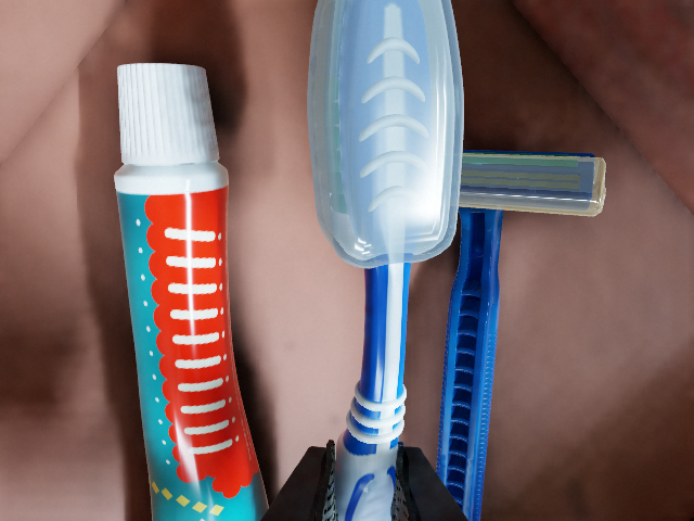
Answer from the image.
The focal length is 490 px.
Of the blue razor at pixel 477,354 and pixel 606,490, nearest the camera position is the blue razor at pixel 477,354.
From the viewpoint of this photo, pixel 170,213 is 86 mm away.
Along the camera's viewing axis, pixel 30,366 is 115 mm out.
The depth gap between pixel 2,183 and the farther pixel 635,492 is 25 mm.
The distance from pixel 30,366 to the blue razor at pixel 477,354 is 103 mm.
The depth of pixel 58,275 is 109 mm.
